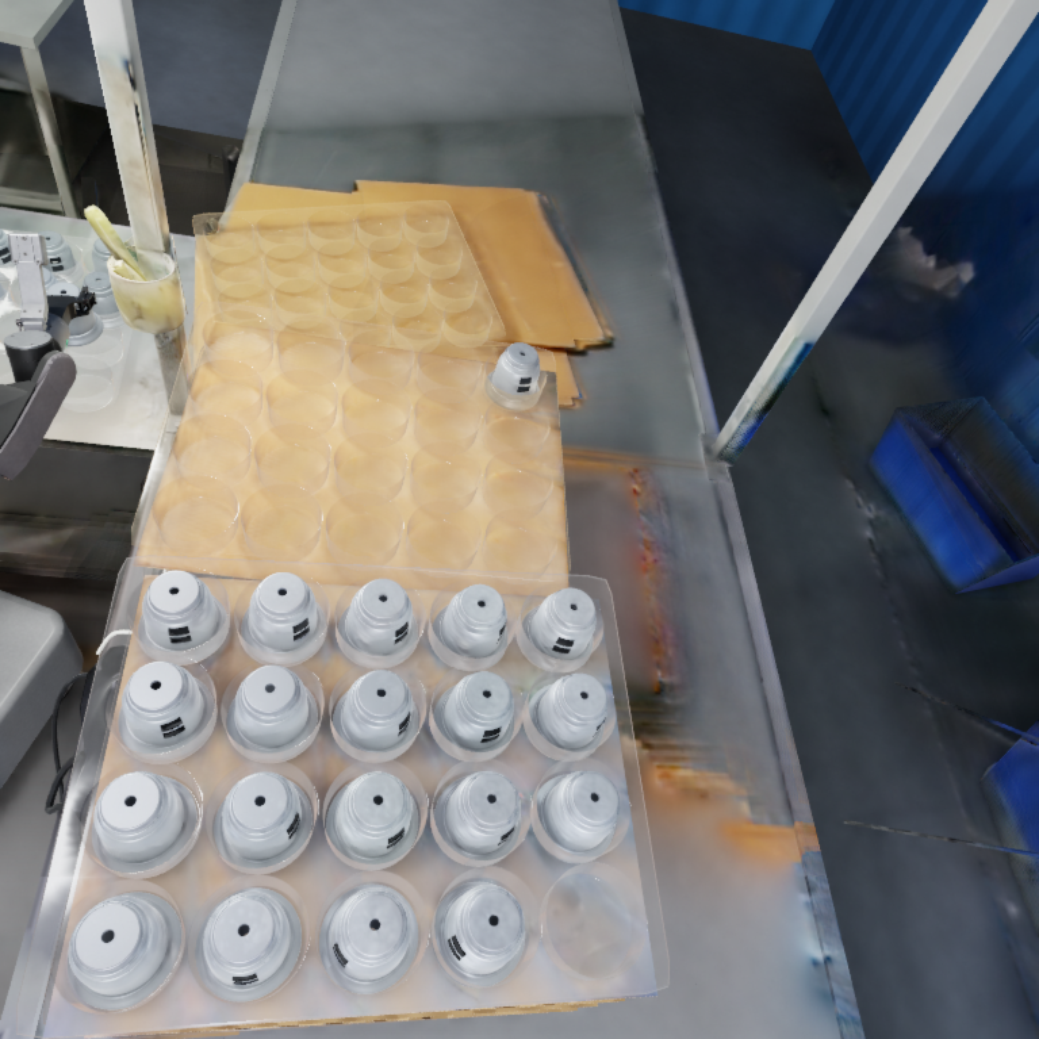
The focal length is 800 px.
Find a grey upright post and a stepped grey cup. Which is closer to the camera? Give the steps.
Grey upright post: pixel (117, 68), depth ≈ 94.7 cm
Stepped grey cup: pixel (240, 974), depth ≈ 66.1 cm
Depths: 66.1 < 94.7
Closer to the camera: stepped grey cup
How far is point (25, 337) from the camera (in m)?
1.115
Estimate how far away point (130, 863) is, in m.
0.730
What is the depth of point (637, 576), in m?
1.459
